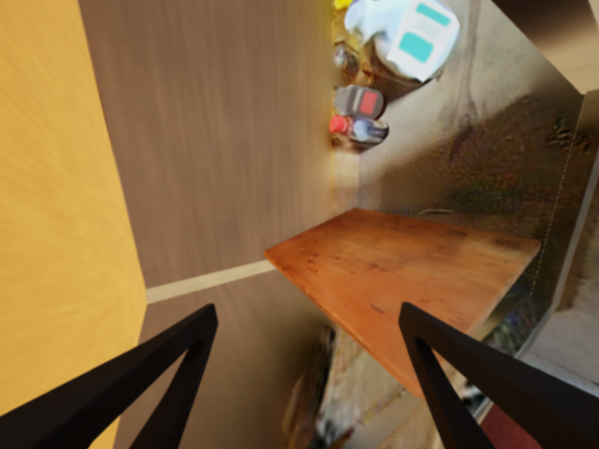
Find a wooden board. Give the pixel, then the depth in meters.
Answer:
(435, 273), 0.305 meters

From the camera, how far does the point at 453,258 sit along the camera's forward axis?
1.070ft

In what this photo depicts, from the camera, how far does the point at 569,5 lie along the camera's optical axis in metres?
0.122

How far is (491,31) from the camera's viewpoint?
33.7cm

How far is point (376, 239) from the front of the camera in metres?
0.437

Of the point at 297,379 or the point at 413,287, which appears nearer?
the point at 297,379

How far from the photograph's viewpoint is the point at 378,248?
40.4 centimetres

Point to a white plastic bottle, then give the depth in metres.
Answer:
[429,35], 0.338 metres

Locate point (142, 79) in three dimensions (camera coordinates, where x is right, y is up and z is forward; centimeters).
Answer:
(-26.7, 24.8, 35.3)

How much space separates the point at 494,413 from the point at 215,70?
0.879 m

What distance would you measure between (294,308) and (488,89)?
51.8 centimetres

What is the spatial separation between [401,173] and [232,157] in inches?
16.21

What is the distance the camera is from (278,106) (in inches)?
18.79

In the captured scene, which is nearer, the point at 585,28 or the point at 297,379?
the point at 585,28

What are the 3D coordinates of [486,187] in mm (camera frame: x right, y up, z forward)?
(350, 69, 371)

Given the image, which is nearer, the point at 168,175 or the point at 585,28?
the point at 585,28

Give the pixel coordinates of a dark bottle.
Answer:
[361, 129]

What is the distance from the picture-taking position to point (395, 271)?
12.99 inches

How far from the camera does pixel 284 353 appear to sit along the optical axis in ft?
0.896

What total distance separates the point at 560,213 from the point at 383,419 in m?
0.380

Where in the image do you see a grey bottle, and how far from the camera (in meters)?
(356, 102), 0.485 meters
